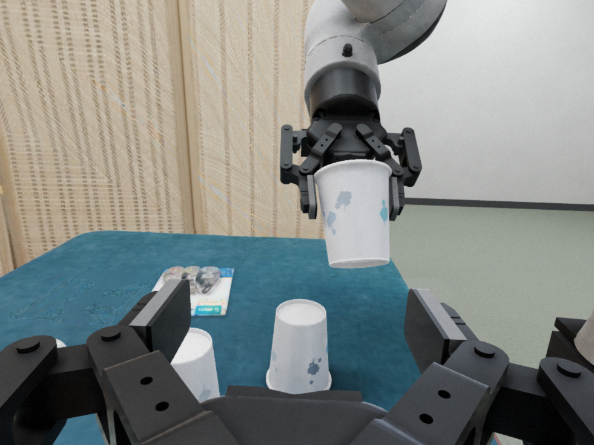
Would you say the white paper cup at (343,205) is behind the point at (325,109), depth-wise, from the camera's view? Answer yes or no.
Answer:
No.
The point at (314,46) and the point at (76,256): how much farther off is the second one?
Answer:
by 310 millimetres
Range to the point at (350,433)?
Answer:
That's 73 millimetres.
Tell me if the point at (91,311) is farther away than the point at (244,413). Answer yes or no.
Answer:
Yes.
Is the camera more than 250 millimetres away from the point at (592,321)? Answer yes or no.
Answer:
Yes.
